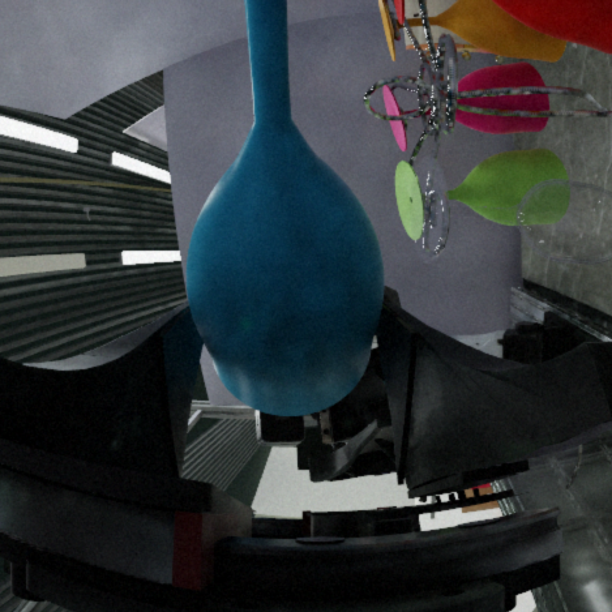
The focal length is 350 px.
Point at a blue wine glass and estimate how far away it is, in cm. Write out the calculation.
Position in the image: (304, 311)
Opposite edges: (202, 208), (364, 208)
Apparent span = 364 - 202 = 162 px
Physical span ≈ 4.9 cm
Distance = focal length * physical span / apparent span = 350 * 4.9 / 162 = 10.6 cm
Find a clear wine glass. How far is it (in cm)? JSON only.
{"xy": [580, 209], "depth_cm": 17.8}
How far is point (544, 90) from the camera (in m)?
0.17
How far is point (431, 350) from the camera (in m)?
0.09
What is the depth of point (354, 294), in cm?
10.3
